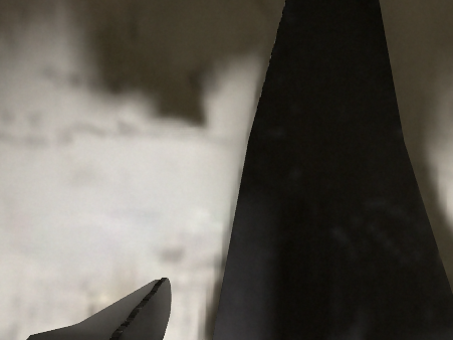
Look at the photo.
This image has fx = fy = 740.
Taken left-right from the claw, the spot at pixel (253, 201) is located 0.02 m left.
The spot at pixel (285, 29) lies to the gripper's left.
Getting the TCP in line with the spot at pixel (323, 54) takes 0.00 m left and 0.04 m up.
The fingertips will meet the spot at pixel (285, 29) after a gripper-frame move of 0.01 m left, 0.05 m up and 0.01 m forward.
